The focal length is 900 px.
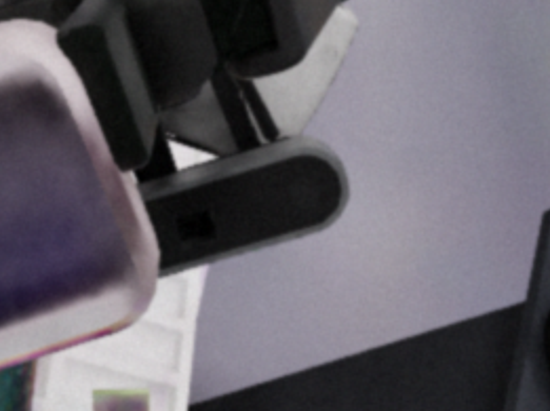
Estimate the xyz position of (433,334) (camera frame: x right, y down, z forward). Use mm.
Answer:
(165, 135, 942)

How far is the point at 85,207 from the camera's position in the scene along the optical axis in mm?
129

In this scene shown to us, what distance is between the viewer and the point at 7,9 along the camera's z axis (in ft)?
0.629

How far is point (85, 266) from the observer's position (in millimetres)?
132

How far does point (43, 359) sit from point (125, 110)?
2.774ft

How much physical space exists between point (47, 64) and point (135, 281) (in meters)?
0.034

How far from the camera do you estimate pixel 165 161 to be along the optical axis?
0.310 metres

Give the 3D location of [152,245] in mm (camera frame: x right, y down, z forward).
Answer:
(-19, 6, 138)

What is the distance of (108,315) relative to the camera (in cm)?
13.5

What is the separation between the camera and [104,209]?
0.425 ft

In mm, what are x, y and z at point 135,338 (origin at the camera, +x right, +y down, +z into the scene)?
(-159, 151, 1005)

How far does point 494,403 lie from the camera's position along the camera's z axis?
80.7 centimetres

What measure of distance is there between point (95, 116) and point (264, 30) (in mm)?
52

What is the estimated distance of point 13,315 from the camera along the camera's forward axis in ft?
0.439

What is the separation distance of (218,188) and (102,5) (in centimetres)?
15.0

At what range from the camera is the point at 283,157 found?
0.940 ft

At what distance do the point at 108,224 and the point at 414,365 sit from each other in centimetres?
83.6

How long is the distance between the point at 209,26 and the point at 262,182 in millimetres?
128
